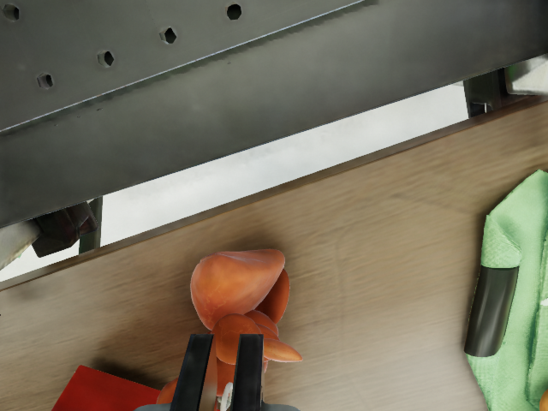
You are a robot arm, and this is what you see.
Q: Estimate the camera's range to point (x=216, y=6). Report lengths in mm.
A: ~157 mm
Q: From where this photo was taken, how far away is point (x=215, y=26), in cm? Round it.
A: ~16 cm
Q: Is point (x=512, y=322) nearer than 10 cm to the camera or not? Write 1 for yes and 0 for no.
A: 0
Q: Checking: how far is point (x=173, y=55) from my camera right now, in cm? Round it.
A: ~16 cm
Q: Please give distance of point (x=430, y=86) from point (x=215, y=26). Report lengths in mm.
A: ~88 mm
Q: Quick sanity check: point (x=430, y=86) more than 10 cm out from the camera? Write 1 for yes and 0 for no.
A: 1
